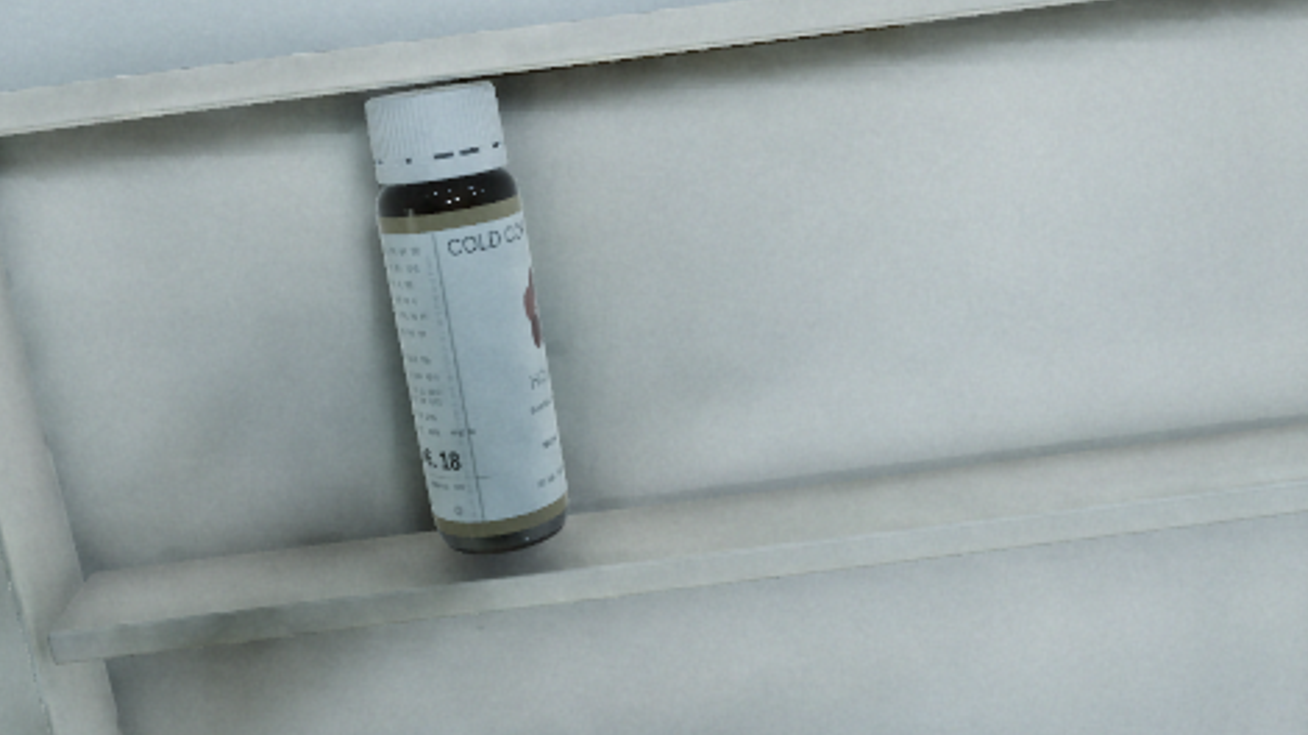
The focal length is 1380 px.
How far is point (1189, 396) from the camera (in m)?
0.26
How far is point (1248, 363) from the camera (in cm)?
25.6
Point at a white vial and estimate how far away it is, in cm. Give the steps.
Location: (466, 419)
Edges: (444, 178), (503, 553)
Size in pixels = √((503 - 444)² + (553 - 178)²) = 380 px
Physical size ≈ 6.4 cm
Depth = focal length · physical size / size in pixels = 1380 · 6.4 / 380 = 23.2 cm
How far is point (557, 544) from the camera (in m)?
0.25
